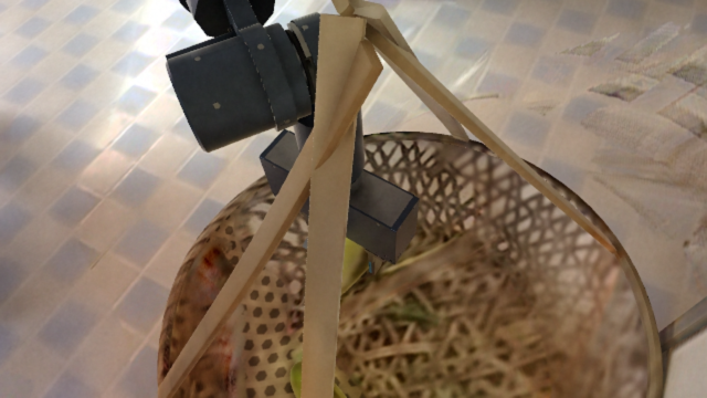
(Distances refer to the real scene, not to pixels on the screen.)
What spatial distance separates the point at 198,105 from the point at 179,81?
1.8cm

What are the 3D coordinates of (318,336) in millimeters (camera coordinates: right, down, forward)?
(-19, 75, 266)

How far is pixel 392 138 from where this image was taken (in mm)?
626

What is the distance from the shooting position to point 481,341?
589 mm

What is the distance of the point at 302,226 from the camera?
0.656m

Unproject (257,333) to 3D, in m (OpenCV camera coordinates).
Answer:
(-0.120, 0.168, 0.612)

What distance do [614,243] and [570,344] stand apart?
0.138 metres

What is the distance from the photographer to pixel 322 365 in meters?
0.273

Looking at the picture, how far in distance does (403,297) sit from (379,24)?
0.466 metres

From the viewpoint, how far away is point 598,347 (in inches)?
20.96

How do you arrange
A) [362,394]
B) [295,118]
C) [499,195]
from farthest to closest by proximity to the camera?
[499,195]
[362,394]
[295,118]

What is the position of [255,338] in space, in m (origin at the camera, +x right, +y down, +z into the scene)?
(-0.121, 0.174, 0.608)

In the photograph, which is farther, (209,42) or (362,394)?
(362,394)

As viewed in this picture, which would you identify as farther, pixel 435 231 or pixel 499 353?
pixel 435 231

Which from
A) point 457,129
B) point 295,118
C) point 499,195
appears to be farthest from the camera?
point 499,195

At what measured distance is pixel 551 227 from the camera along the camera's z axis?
59.3 centimetres

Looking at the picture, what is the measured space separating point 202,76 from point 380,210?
8.11 inches

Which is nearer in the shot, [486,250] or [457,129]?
[457,129]

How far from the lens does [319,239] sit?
0.791ft

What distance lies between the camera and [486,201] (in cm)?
64.6

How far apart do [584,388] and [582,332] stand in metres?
0.062

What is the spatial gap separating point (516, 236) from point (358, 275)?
21.2 cm

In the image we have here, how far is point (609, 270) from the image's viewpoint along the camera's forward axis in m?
0.528
